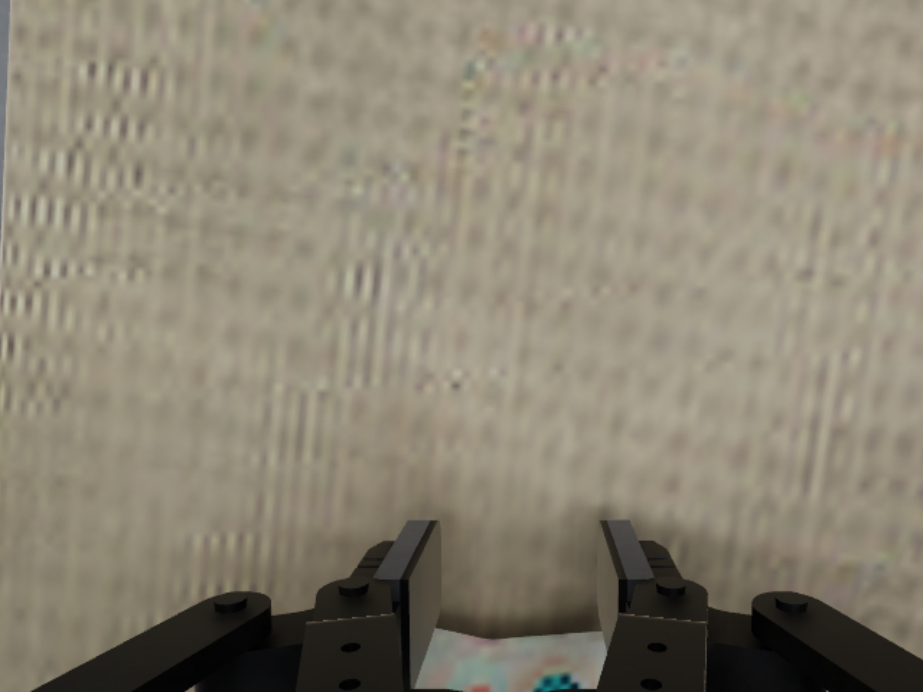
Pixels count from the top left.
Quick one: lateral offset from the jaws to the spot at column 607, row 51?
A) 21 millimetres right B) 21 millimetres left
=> A
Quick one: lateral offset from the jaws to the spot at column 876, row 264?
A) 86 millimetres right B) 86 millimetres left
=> A
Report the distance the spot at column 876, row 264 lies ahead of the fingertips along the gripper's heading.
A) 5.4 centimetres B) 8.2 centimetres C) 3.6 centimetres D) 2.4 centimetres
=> D
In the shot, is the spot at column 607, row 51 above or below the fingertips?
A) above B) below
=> A
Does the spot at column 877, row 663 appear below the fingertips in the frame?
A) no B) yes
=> B
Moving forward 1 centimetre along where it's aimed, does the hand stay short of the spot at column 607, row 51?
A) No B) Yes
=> B
